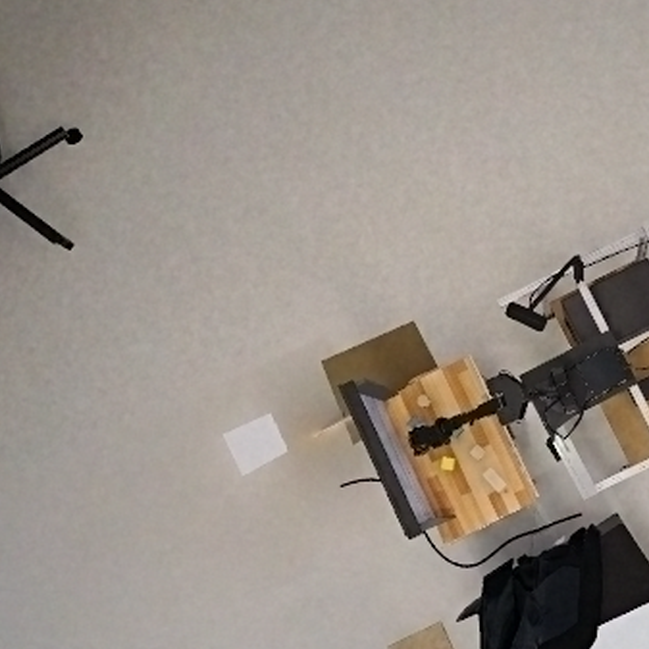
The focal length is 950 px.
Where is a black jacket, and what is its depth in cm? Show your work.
Location: (545, 632)
Endpoints: (479, 639), (602, 583)
Span in pixels = sqrt((602 - 479)^2 + (639 - 583)^2) = 135 px
Real span ≈ 32.7 cm
Depth = focal length * real span / span in pixels = 950 * 32.7 / 135 = 230.1 cm
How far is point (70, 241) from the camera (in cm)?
316.0
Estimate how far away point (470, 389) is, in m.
2.388
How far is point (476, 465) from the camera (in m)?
2.364
